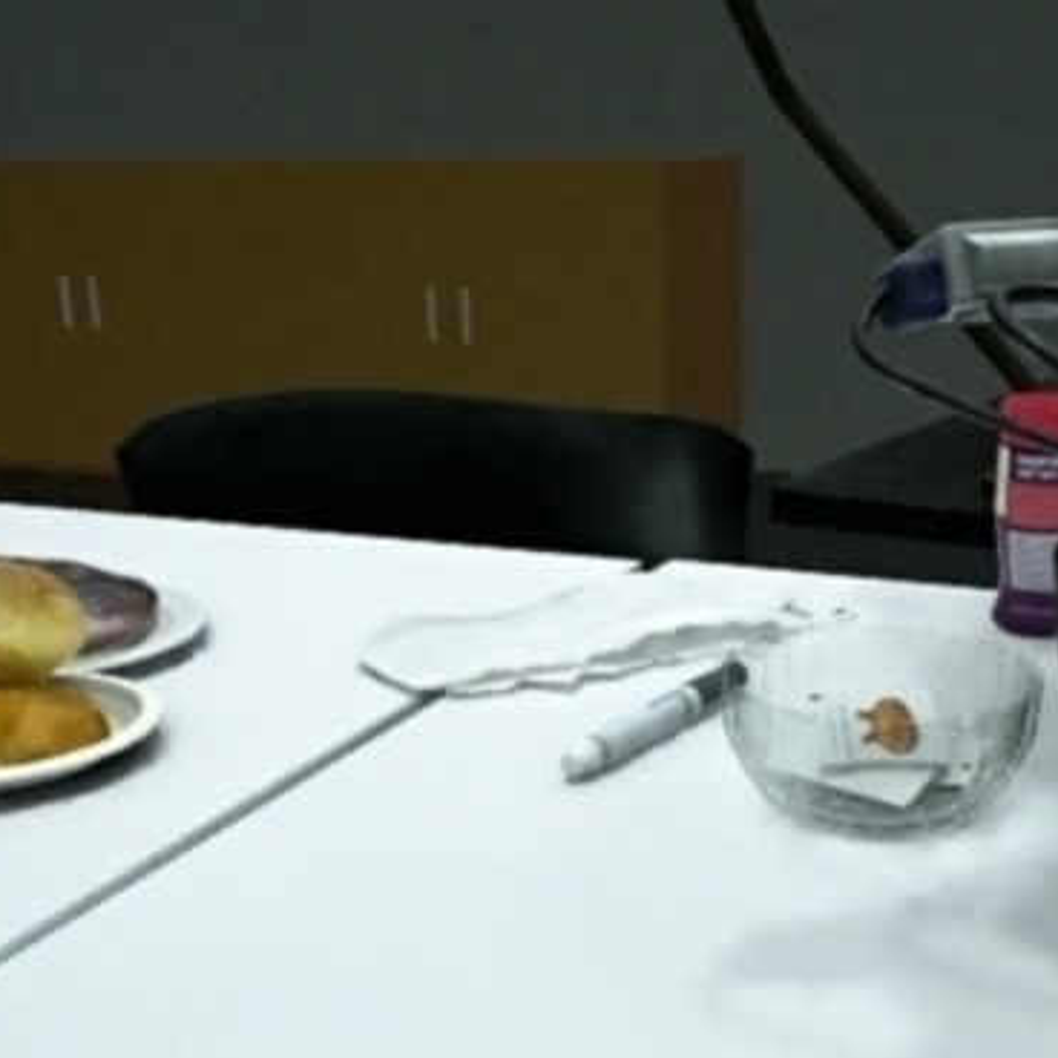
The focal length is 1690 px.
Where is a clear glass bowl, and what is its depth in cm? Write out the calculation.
Position in the image: (763, 723)
Opposite edges: (725, 731), (1037, 731)
Size in pixels = 1037 - 725 = 312 px
Real size ~ 11.6 cm
Distance = focal length * real size / size in pixels = 1690 * 11.6 / 312 = 62.8 cm
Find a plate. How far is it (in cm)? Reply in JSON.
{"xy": [133, 700], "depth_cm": 76.5}
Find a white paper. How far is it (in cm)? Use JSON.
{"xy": [524, 639], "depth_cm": 87.4}
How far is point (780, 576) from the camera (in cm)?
100.7
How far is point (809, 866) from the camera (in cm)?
61.7
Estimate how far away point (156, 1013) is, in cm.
52.0
